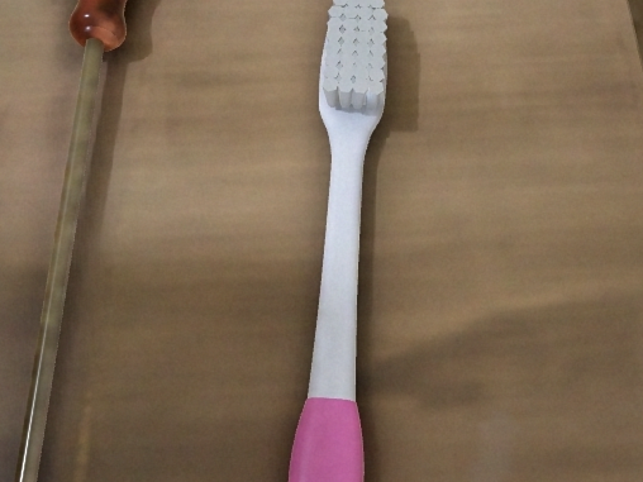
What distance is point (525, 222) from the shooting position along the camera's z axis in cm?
16.9

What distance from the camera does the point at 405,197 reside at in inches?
6.70

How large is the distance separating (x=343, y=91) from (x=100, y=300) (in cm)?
5.7

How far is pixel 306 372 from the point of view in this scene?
0.157 m

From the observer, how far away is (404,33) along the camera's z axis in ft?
0.606

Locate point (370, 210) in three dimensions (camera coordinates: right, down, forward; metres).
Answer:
(0.009, -0.006, 0.169)

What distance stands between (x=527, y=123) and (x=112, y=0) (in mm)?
83

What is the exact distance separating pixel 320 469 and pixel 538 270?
0.177 feet

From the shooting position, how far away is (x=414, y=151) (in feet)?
0.571

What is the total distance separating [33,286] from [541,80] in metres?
0.104

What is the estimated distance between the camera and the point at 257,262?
0.540 ft

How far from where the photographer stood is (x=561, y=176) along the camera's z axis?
6.79 inches

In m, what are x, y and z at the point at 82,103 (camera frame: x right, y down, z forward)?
(-0.044, -0.025, 0.169)

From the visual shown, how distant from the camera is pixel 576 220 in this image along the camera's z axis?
0.169 meters

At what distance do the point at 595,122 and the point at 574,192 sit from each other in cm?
1.6

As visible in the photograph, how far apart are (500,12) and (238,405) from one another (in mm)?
95

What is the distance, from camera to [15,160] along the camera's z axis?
0.172 meters

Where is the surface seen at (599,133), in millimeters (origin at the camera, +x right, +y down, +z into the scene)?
(53, -21, 176)
